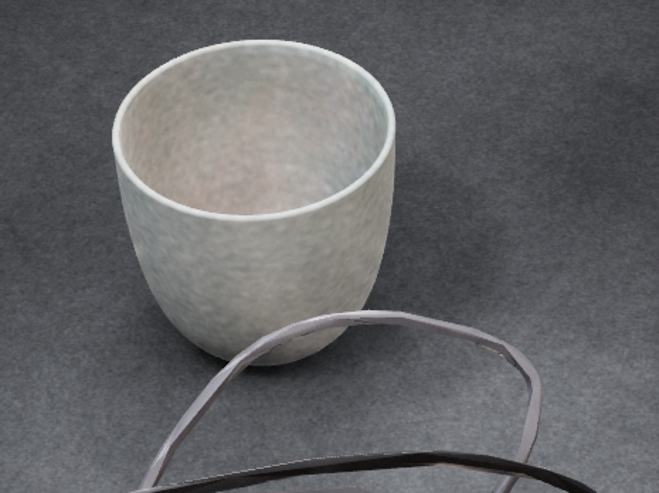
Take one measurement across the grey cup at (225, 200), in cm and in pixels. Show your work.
Actual span ≈ 10.3 cm
Edge pixels: (130, 233), (395, 144)
Span in the image = √((395 − 130)² + (233 − 144)²) = 280 px
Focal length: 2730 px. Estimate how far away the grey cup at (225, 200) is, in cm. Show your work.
Distance = focal length × actual span / span in the image = 2730 × 10.3 / 280 = 100.4 cm
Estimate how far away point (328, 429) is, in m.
1.028
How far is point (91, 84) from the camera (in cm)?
119.5
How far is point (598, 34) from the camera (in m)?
1.198
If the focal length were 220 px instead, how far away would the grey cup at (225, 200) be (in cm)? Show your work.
Distance = focal length × actual span / span in the image = 220 × 10.3 / 280 = 8.1 cm
